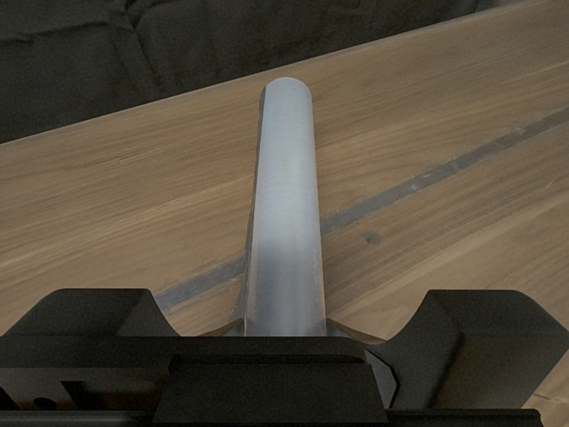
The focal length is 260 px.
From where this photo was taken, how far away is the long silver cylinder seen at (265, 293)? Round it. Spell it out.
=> Fourteen centimetres.
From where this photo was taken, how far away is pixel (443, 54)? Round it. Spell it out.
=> Forty-two centimetres.
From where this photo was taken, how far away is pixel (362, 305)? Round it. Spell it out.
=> Twenty-three centimetres.
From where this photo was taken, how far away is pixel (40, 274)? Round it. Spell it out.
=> Twenty-four centimetres.
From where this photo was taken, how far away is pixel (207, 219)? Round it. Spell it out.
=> Twenty-seven centimetres.
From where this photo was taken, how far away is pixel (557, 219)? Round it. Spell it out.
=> Twenty-eight centimetres.
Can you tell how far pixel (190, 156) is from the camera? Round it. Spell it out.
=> Thirty-one centimetres.
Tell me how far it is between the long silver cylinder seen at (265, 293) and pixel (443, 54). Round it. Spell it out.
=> Forty-eight centimetres.
